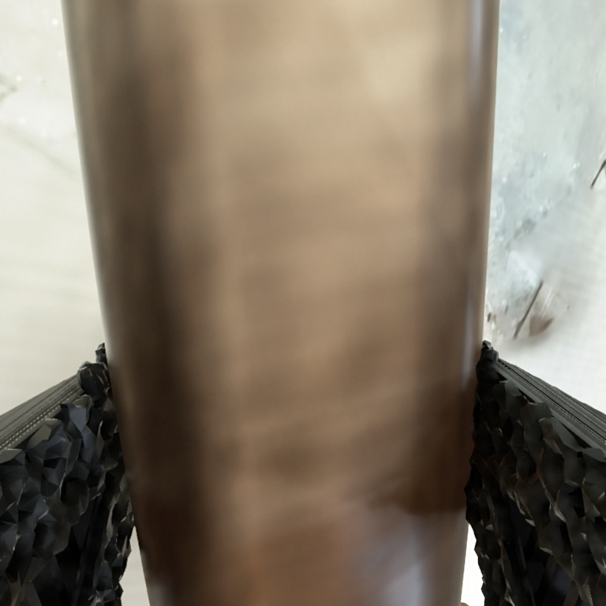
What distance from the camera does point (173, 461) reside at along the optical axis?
0.226 feet

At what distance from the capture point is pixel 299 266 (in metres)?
0.07

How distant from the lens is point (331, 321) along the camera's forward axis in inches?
2.68

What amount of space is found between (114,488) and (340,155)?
50 mm

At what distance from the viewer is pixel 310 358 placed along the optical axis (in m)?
0.07

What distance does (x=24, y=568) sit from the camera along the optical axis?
5.4cm

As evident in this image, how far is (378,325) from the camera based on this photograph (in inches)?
2.77

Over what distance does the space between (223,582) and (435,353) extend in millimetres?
39

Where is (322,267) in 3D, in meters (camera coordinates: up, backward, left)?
(0.004, -0.066, -0.002)

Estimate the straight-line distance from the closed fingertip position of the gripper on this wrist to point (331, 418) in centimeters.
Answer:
2.0

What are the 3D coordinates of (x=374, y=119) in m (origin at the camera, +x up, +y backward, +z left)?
(0.019, -0.062, -0.007)

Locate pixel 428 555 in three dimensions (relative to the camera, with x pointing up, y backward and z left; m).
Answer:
(-0.036, -0.086, -0.018)

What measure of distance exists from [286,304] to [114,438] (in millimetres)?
32

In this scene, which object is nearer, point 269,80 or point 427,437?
point 269,80

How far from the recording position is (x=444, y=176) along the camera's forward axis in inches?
2.66

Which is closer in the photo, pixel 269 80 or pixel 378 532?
pixel 269 80

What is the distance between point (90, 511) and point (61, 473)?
0.02 meters

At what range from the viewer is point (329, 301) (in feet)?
0.22

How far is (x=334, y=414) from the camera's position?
72 millimetres

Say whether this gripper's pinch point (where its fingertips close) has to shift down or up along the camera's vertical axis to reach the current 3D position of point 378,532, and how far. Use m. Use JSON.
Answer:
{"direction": "down", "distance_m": 0.018}

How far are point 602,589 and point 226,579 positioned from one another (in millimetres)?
44

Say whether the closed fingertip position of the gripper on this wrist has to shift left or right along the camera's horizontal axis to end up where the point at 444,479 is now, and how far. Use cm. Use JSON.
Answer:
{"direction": "right", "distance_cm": 2.0}

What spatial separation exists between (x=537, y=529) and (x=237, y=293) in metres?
0.04

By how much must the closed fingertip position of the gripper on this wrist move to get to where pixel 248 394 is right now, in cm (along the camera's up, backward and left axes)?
(0.2, 2.5, 0.6)
